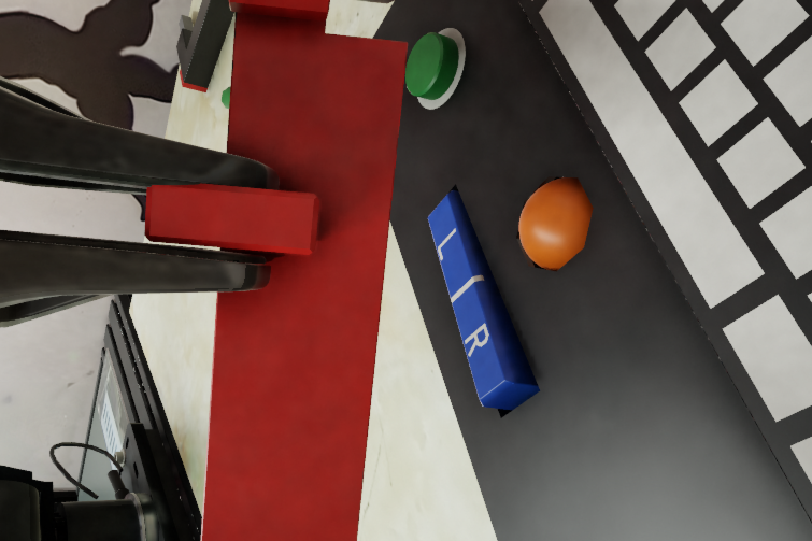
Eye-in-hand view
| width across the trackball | 1.8 cm |
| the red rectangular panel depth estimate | 14.0 cm |
